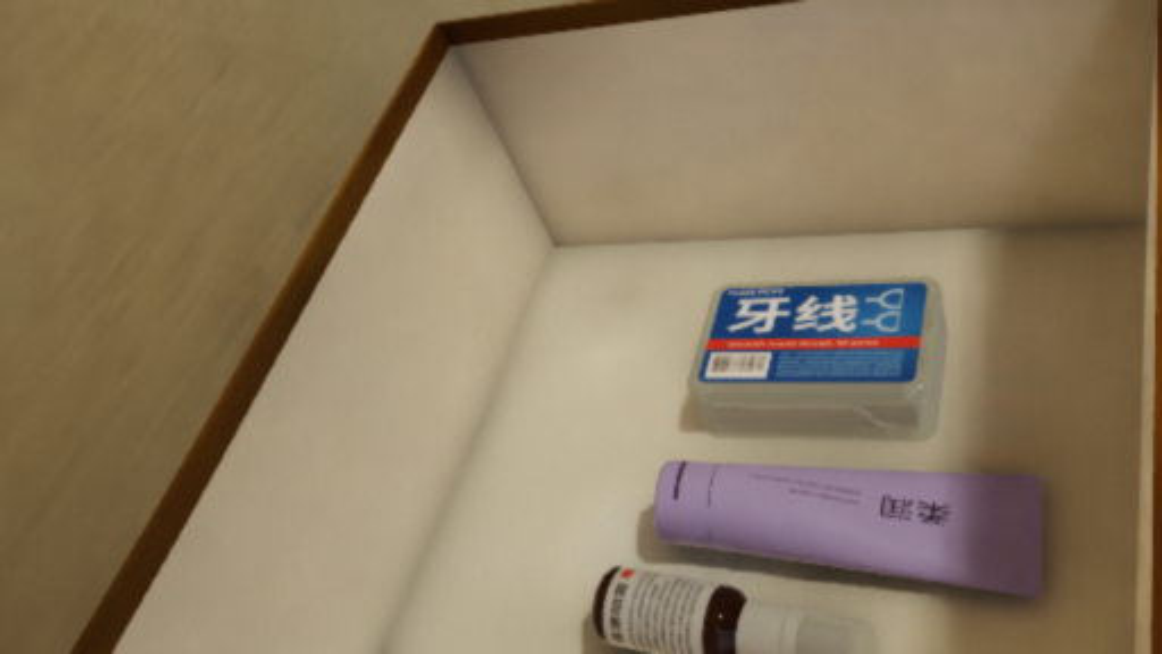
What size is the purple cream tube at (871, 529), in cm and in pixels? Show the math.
Real size ~ 12.1 cm
Edges: (653, 520), (1041, 536)
Size in the image = sqrt((1041 - 653)**2 + (536 - 520)**2) = 388 px
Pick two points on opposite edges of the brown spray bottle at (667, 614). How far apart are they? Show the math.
Real size ~ 6.1 cm
Edges: (592, 601), (780, 635)
Size in the image = sqrt((780 - 592)**2 + (635 - 601)**2) = 191 px
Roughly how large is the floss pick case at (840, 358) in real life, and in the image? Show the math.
Real size ~ 8.7 cm
Edges: (694, 358), (943, 358)
Size in the image = 943 - 694 = 249 px
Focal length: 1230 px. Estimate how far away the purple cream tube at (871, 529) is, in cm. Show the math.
Distance from the camera = focal length * real size / size in the image = 1230 * 12.1 / 388 = 38.4 cm
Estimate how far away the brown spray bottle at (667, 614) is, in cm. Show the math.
Distance from the camera = focal length * real size / size in the image = 1230 * 6.1 / 191 = 39.3 cm
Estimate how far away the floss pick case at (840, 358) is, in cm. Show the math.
Distance from the camera = focal length * real size / size in the image = 1230 * 8.7 / 249 = 43.0 cm
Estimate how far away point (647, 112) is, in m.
0.489
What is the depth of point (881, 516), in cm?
38.7
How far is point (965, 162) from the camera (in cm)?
46.5
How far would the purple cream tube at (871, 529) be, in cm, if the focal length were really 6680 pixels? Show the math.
Distance from the camera = focal length * real size / size in the image = 6680 * 12.1 / 388 = 208.3 cm
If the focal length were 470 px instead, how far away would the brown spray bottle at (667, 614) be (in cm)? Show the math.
Distance from the camera = focal length * real size / size in the image = 470 * 6.1 / 191 = 15.0 cm
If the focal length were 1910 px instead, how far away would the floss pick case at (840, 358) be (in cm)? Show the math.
Distance from the camera = focal length * real size / size in the image = 1910 * 8.7 / 249 = 66.7 cm
